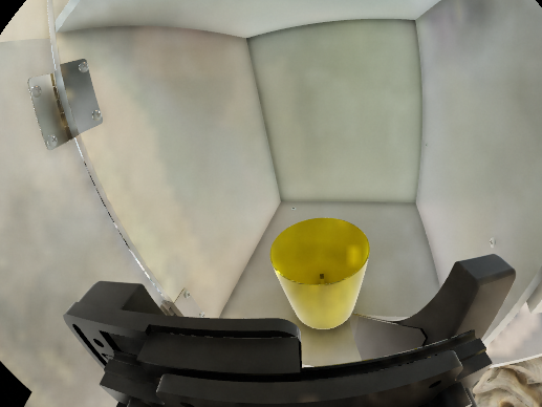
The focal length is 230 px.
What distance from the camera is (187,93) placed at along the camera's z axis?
187 millimetres

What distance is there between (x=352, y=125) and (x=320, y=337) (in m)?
0.276

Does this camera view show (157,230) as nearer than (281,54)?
Yes

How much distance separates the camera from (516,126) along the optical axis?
0.233 ft

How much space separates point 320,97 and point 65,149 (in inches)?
11.90

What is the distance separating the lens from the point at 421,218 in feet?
0.960

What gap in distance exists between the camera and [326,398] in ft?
0.073

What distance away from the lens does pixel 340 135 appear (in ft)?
1.059

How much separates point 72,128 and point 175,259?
12.7cm

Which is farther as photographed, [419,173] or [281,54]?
[419,173]

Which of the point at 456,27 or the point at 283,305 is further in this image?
the point at 283,305

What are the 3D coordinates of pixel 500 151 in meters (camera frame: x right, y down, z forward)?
(0.142, -0.037, 0.092)

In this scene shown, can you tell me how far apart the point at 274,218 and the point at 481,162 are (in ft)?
0.989

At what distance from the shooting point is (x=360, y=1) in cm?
15.6

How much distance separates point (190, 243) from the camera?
0.642ft

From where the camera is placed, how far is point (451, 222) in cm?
18.0

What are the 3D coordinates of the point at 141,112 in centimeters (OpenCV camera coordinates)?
(-9.4, -6.7, 14.2)

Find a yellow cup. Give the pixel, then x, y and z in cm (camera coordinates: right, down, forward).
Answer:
(321,253), at (4.9, 4.8, 22.0)
